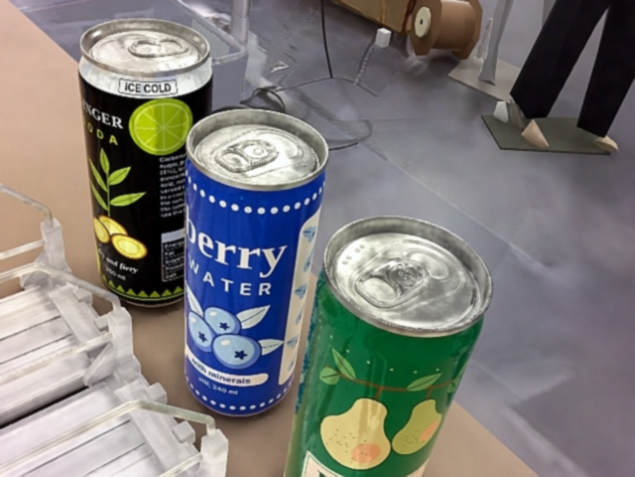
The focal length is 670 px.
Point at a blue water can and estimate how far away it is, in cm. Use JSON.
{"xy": [251, 288], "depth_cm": 25.3}
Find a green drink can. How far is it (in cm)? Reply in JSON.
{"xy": [417, 354], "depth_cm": 18.6}
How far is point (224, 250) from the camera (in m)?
0.243
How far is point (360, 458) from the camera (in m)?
0.218
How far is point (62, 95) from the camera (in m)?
0.510
